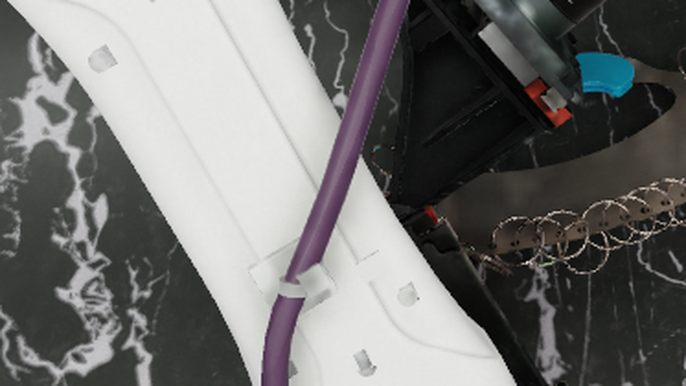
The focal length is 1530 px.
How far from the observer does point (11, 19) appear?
2.471ft

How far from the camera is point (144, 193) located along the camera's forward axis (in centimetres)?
73.8

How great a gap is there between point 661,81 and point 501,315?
200mm

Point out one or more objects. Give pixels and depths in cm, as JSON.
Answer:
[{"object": "ring-edged oval disc", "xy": [572, 190], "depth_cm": 66.3}]

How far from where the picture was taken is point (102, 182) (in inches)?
29.11

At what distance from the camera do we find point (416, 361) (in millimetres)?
370

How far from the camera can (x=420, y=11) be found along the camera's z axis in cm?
62.3

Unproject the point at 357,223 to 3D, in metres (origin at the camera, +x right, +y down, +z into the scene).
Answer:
(0.003, 0.007, 0.362)

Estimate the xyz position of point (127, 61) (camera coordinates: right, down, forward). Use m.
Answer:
(-0.048, -0.029, 0.343)

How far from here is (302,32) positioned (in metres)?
0.746

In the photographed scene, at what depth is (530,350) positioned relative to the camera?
72.0 centimetres

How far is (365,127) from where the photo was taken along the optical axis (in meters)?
0.346
